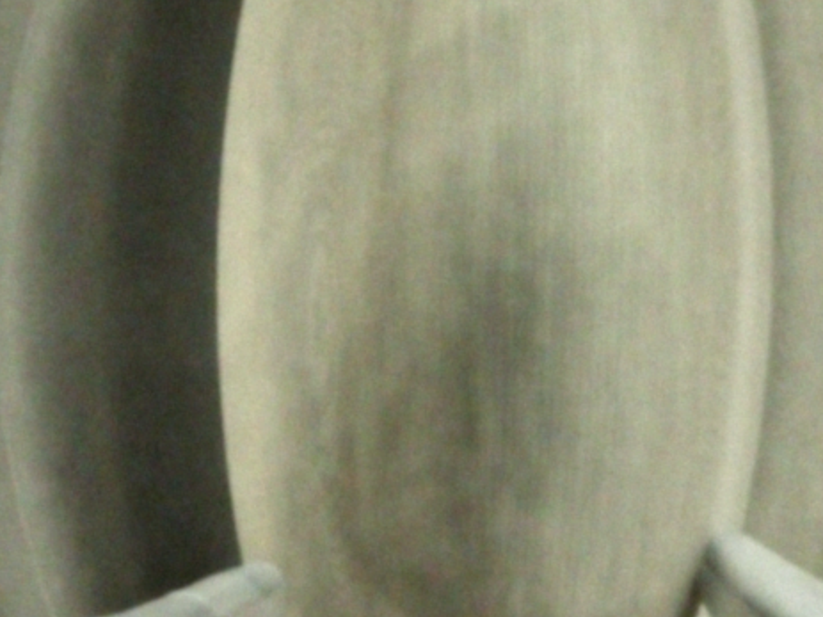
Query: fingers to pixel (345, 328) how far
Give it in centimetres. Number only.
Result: 5.4
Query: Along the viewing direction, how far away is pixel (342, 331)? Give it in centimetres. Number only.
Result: 8.6
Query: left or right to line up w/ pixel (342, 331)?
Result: left
